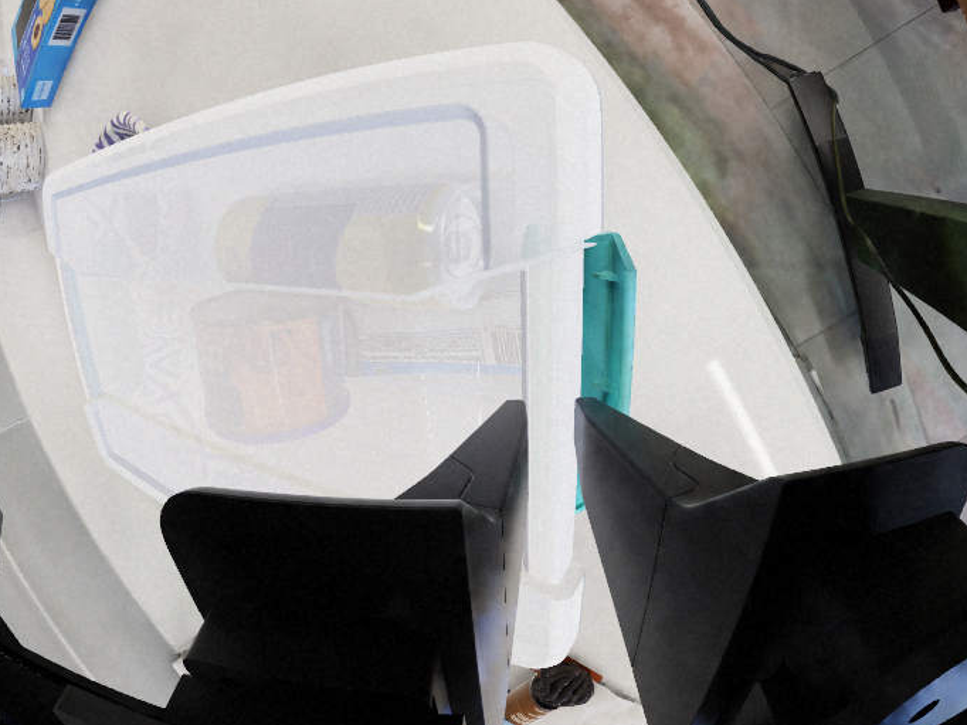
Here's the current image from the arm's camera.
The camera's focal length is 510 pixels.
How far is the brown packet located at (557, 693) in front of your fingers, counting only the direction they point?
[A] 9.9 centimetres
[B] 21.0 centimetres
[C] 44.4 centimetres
[A]
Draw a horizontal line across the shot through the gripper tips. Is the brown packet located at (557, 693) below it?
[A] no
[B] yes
[B]
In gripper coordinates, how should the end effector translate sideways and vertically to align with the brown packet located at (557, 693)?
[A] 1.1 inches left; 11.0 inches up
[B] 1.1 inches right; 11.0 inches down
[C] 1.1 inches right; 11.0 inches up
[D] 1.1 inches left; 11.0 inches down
[B]
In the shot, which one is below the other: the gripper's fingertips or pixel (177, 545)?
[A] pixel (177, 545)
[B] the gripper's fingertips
[A]
